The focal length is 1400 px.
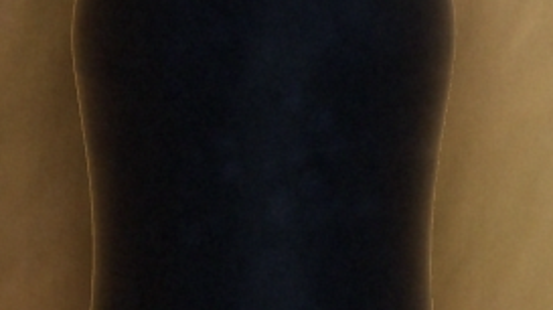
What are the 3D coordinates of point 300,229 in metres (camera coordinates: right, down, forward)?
(0.001, 0.004, 0.084)

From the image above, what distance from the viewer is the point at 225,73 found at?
3.19 inches

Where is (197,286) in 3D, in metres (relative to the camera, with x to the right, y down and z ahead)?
(-0.005, 0.008, 0.085)

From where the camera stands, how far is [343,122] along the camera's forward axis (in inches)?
3.26

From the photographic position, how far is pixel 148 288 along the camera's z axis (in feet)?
0.286

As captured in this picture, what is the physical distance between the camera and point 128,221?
0.288 feet

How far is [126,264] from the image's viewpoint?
89 mm

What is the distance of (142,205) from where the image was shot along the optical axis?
86mm

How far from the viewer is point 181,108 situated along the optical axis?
0.271 feet

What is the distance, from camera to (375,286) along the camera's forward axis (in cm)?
8.7

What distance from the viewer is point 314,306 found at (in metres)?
0.085

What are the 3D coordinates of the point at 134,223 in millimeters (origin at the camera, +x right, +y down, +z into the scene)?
(-9, 4, 87)

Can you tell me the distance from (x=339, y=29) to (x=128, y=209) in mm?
18
